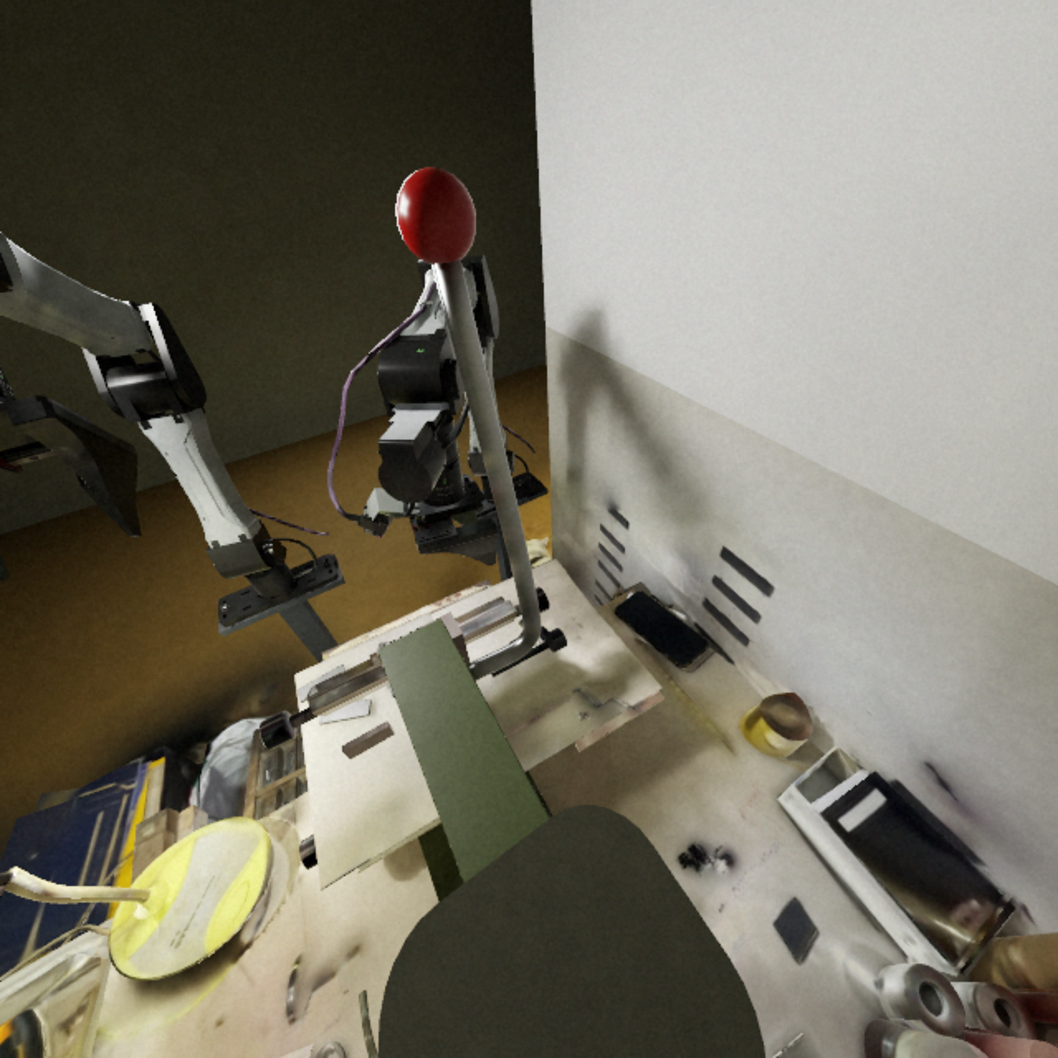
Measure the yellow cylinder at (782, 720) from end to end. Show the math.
Actual span ≈ 10.0 cm
Edge pixels: (755, 747), (802, 701)
Span in the image = sqrt((802 - 755)^2 + (747 - 701)^2) = 66 px
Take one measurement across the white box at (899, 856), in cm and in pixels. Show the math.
Actual span ≈ 12.3 cm
Edge pixels: (861, 899), (930, 824)
Span in the image = sqrt((930 - 861)^2 + (899 - 824)^2) = 102 px
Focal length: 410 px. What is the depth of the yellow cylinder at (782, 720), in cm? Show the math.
Distance from the camera = focal length * actual span / span in the image = 410 * 10.0 / 66 = 62.1 cm
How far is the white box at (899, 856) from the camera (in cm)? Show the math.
Distance from the camera = focal length * actual span / span in the image = 410 * 12.3 / 102 = 49.4 cm
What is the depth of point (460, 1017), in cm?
18.5
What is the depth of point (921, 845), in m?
0.488
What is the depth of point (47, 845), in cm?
79.0
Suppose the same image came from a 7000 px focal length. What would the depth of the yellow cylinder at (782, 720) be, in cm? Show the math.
Distance from the camera = focal length * actual span / span in the image = 7000 * 10.0 / 66 = 1060.6 cm
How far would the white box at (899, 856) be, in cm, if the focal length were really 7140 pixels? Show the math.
Distance from the camera = focal length * actual span / span in the image = 7140 * 12.3 / 102 = 861.0 cm
